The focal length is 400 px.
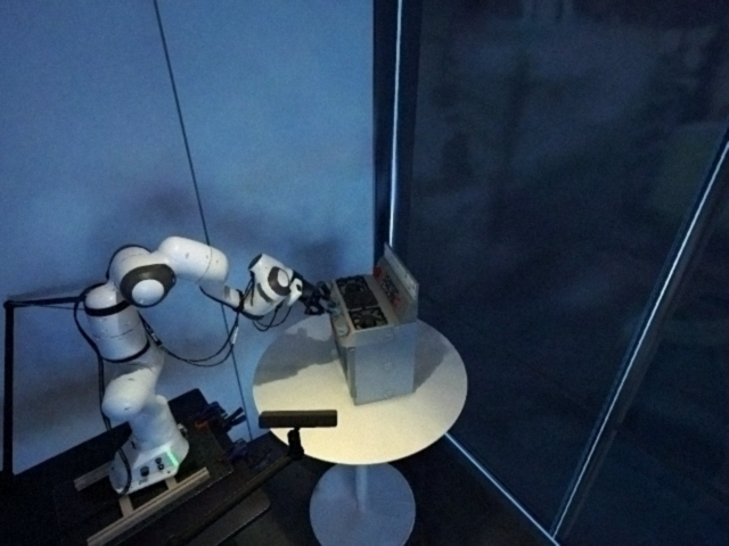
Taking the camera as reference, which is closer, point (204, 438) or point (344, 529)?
point (204, 438)

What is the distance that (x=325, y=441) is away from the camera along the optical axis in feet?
4.668

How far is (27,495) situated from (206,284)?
902mm

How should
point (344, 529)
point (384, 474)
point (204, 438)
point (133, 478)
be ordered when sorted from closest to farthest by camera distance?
point (133, 478)
point (204, 438)
point (344, 529)
point (384, 474)

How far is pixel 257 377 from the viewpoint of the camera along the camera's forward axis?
1.700 meters

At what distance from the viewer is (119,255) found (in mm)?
1005

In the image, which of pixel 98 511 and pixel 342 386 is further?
pixel 342 386

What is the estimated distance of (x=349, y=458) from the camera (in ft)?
4.475

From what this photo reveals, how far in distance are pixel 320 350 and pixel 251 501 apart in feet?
2.379

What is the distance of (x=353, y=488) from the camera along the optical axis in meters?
2.340

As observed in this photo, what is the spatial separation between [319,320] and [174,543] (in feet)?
4.366

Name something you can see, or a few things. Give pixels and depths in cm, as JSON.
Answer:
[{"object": "grey toy stove", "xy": [377, 331], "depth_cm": 140.1}]

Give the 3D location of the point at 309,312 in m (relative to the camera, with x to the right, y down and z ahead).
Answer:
(-0.197, 0.140, 1.421)

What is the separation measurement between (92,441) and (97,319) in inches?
28.36

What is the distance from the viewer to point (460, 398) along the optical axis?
1590mm

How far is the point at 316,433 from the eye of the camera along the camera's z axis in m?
1.452

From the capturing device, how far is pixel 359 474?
2.071 m

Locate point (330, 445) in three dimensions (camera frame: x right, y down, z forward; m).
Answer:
(-0.119, 0.611, 1.411)
